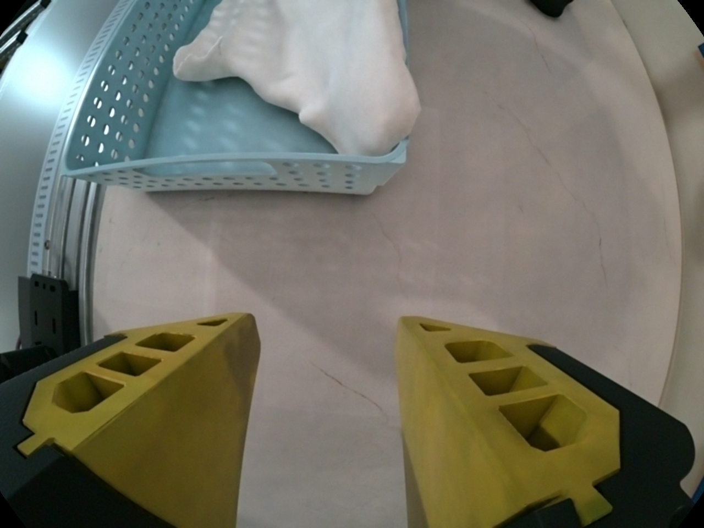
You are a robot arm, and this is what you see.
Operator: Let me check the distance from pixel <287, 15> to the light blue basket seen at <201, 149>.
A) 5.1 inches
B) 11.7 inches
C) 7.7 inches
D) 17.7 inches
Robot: A
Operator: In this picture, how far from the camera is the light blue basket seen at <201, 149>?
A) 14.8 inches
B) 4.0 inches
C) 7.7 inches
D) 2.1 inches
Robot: C
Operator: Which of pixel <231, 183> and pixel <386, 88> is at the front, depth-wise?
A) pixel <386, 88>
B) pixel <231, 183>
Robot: A
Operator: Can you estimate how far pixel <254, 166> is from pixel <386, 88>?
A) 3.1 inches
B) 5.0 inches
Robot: B
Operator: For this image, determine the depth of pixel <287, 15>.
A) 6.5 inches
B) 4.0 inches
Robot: A
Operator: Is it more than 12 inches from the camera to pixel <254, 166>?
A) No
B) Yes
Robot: A
